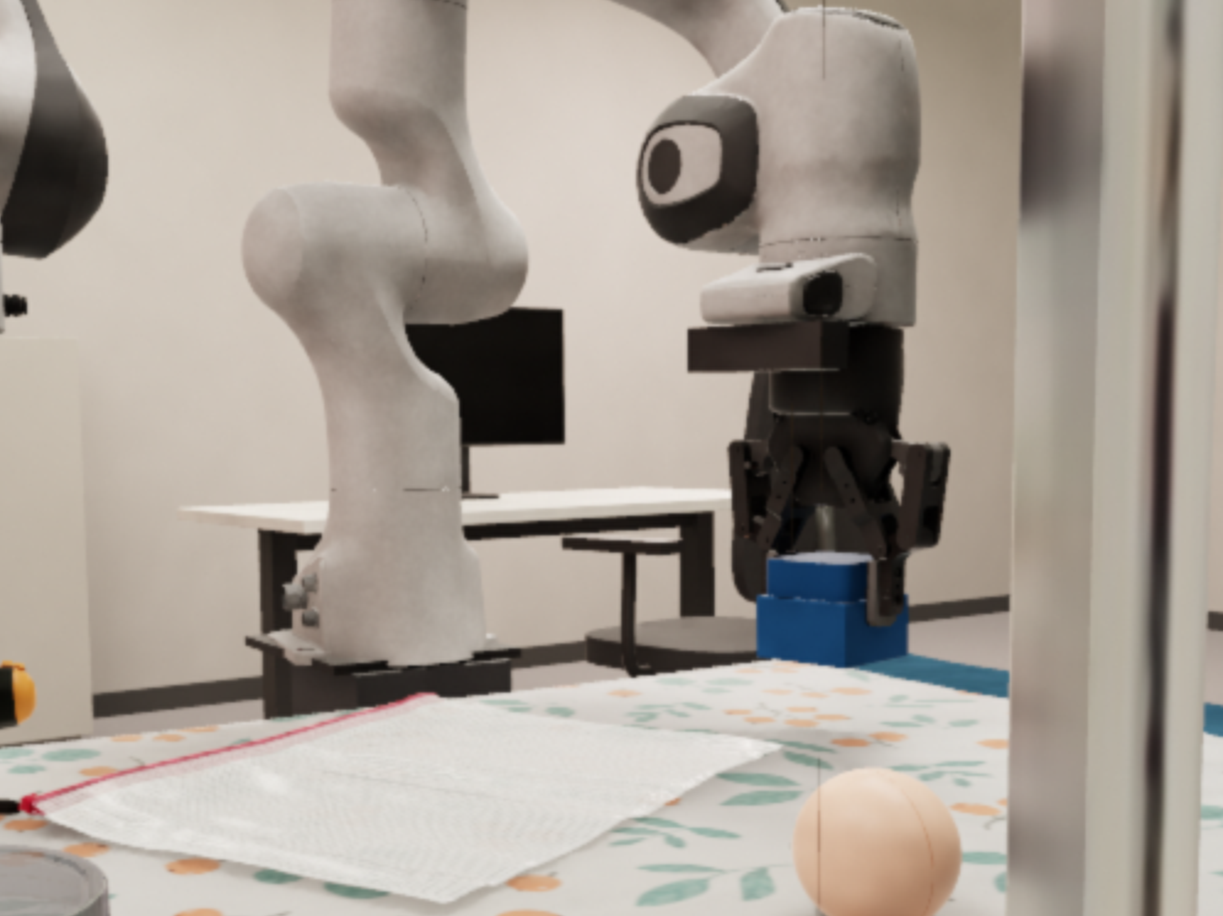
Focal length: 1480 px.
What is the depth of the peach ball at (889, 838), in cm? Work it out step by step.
Actual size ≈ 5.9 cm
Endpoints: (820, 908), (935, 793)
Apparent size = √((935 − 820)² + (908 − 793)²) = 163 px
Distance = focal length × actual size / apparent size = 1480 × 5.9 / 163 = 53.6 cm
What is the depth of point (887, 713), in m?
0.956
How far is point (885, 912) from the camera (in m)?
0.527
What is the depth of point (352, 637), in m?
1.196
